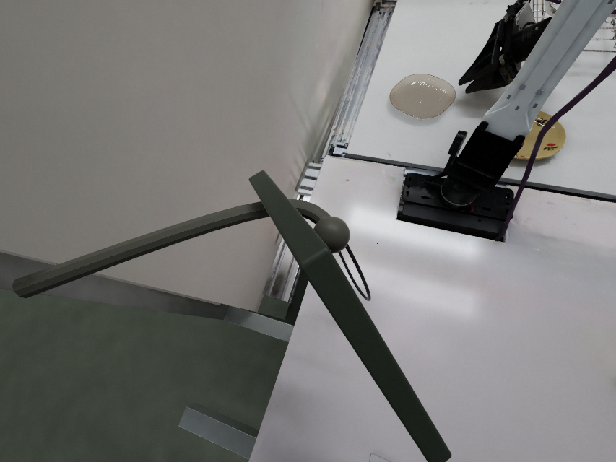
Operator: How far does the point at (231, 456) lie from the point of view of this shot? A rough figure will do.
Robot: It's roughly 104 cm from the lens.
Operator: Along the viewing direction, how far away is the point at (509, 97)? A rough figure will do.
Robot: About 32 cm.
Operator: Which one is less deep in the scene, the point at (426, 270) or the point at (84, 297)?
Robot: The point at (84, 297) is closer.
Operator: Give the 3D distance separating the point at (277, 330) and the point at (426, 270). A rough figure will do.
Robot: They're about 30 cm apart.
